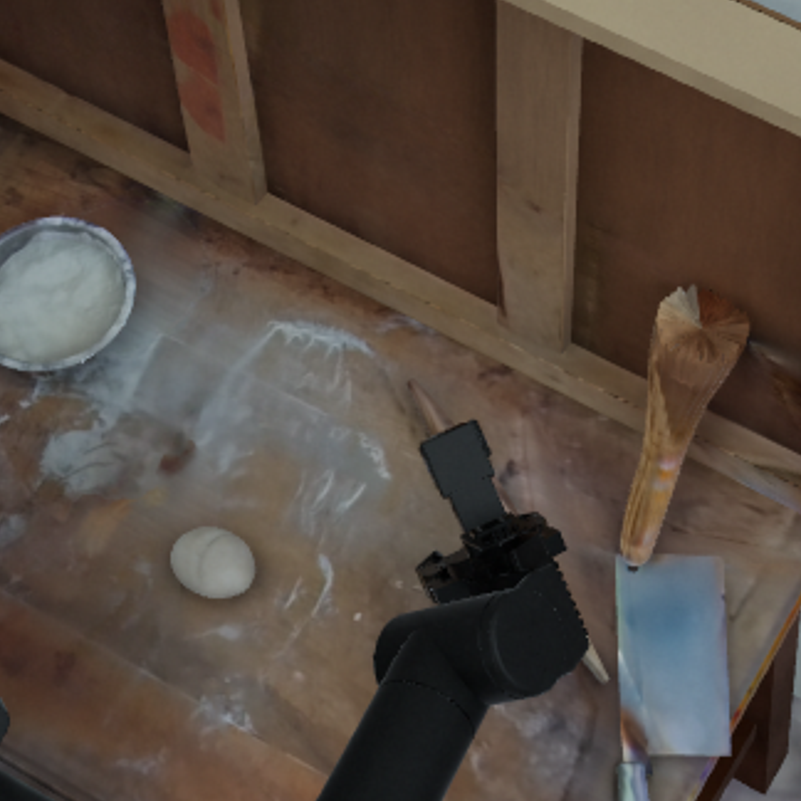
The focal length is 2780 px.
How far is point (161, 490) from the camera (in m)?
2.370
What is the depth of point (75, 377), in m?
2.427
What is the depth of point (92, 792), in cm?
223.5
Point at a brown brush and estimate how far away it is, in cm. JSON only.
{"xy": [698, 359], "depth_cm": 211.2}
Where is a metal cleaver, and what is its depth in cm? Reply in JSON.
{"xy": [656, 626], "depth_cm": 229.6}
